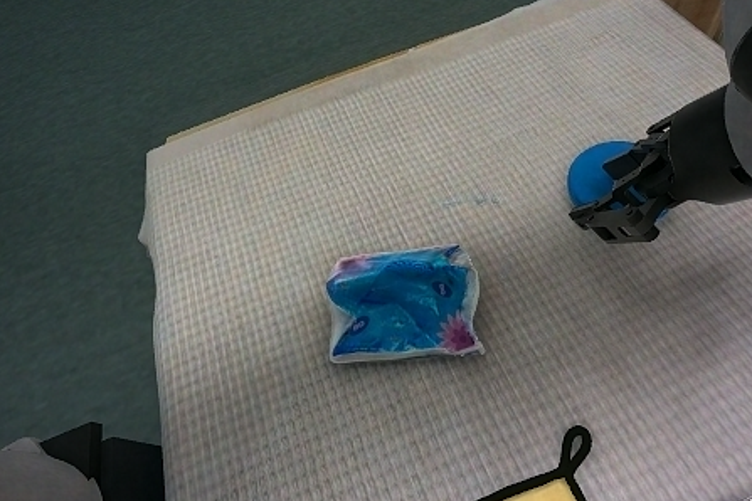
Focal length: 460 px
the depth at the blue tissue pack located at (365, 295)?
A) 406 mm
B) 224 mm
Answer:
A) 406 mm
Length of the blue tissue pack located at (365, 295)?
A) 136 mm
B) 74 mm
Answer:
A) 136 mm
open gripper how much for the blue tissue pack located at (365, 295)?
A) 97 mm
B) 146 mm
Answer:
A) 97 mm
